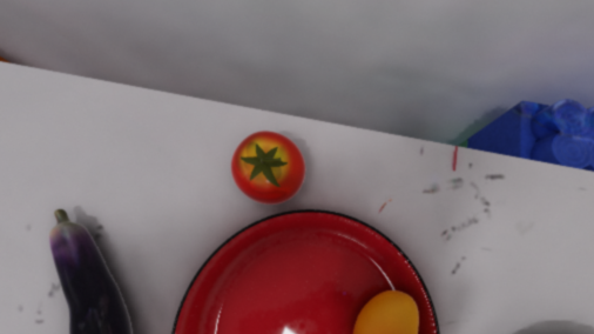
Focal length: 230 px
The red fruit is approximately 7.0 cm in width.
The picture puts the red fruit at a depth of 21.0 cm.
